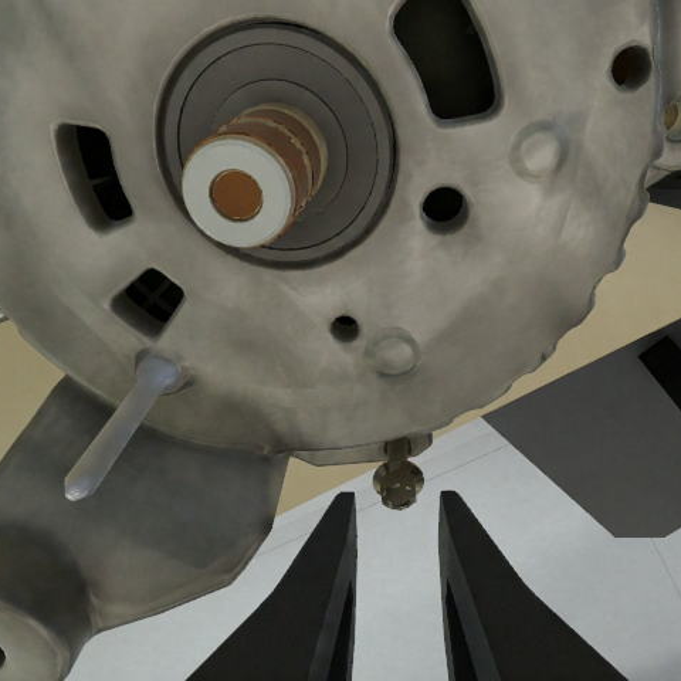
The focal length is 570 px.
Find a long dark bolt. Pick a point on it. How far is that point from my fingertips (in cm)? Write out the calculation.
Where the fingertips would meet: pixel (397, 516), depth ≈ 10.8 cm
Long dark bolt: pixel (409, 478), depth ≈ 11.2 cm
Ahead = object depth - fingertip depth = 11.2 - 10.8 = 0.4 cm
Right of the fingertips ≈ 0.2 cm
Down from the fingertips ≈ -0.6 cm
Total distance = √(ahead² + right² + down²) = √(0.4² + 0.2² + (-0.6)²) = 0.7 cm
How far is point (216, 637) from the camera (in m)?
1.464
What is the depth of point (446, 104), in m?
0.096
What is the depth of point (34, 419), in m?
0.103
